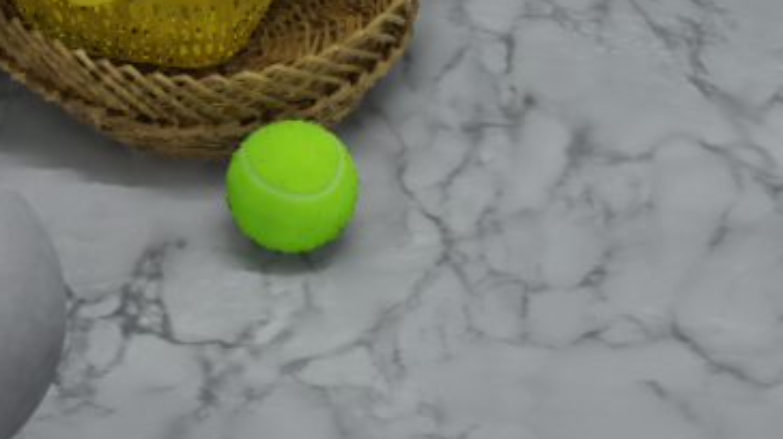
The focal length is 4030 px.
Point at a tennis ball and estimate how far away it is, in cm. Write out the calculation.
Position in the image: (278, 199)
Opposite edges: (226, 186), (359, 186)
Apparent size = 359 − 226 = 133 px
True size ≈ 6.3 cm
Depth = focal length × true size / apparent size = 4030 × 6.3 / 133 = 190.9 cm
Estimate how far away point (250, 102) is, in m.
1.99
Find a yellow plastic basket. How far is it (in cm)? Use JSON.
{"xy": [222, 20], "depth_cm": 197.2}
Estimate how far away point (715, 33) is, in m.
2.02
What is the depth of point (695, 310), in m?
1.86
